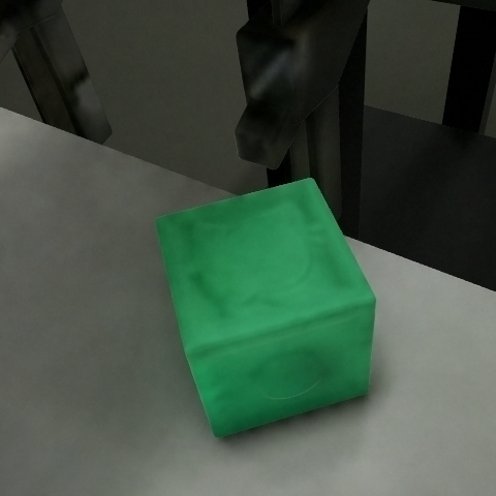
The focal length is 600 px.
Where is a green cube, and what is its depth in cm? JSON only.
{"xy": [233, 291], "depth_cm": 16.9}
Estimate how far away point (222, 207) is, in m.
0.192
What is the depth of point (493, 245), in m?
0.935
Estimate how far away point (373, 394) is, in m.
0.202
